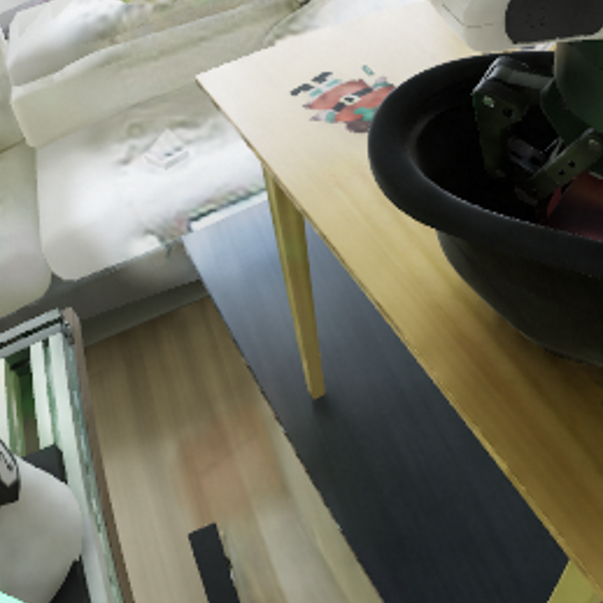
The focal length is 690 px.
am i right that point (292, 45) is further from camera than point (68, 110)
No.
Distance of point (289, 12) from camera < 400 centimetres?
Yes.
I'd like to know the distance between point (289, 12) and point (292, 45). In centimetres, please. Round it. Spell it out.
One hundred six centimetres.
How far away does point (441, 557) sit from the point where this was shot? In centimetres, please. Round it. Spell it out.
Eighty-two centimetres.
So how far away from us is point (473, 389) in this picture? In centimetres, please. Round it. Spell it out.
Thirty-seven centimetres.
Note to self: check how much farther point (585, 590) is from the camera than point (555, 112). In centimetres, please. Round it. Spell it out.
Twelve centimetres.
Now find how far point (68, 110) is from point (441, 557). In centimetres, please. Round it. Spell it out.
One hundred thirty-four centimetres.
